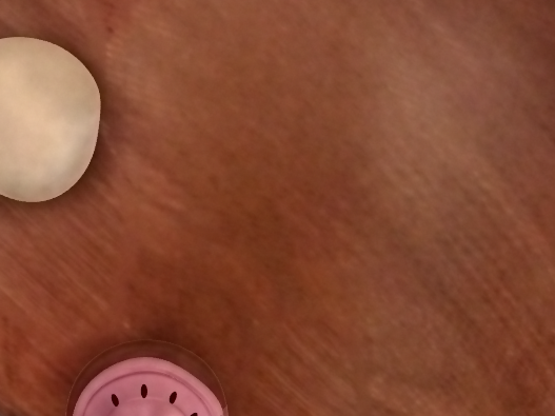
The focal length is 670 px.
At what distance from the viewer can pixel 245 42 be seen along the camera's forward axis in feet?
0.74

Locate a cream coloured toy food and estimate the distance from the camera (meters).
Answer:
(33,90), 0.180 meters

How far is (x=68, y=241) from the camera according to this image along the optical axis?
0.720ft

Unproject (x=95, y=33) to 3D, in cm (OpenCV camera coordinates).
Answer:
(-6.1, -6.0, 21.7)

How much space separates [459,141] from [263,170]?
7.4cm

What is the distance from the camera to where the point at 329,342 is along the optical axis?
238mm

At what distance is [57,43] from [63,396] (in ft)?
0.41

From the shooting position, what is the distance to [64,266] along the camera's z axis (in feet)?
0.72

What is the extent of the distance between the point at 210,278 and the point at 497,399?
4.92 inches

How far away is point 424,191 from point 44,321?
142 mm

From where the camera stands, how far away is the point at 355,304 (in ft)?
0.78

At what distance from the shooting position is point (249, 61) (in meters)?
0.23

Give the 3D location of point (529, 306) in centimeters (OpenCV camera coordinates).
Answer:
(10.0, 3.8, 25.1)

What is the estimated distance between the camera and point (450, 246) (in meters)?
0.24

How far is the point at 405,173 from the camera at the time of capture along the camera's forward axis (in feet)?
0.78
